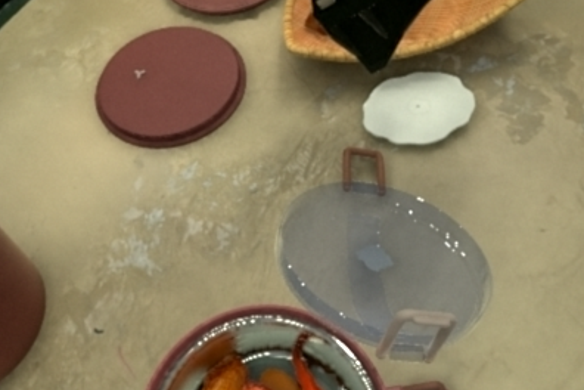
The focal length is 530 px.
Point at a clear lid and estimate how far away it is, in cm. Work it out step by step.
Pixel: (429, 275)
Edges: (300, 193), (462, 338)
Apparent size = sqrt((462 - 300)**2 + (338 - 193)**2) = 217 px
Actual size ~ 14.7 cm
Distance = focal length * actual size / apparent size = 530 * 14.7 / 217 = 35.9 cm
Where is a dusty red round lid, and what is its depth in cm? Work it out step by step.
Pixel: (168, 70)
Edges: (96, 87), (246, 87)
Apparent size = 246 - 96 = 150 px
Actual size ~ 14.0 cm
Distance = focal length * actual size / apparent size = 530 * 14.0 / 150 = 49.5 cm
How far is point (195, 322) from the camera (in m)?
0.39
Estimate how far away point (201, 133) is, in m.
0.46
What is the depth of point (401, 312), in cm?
27.0
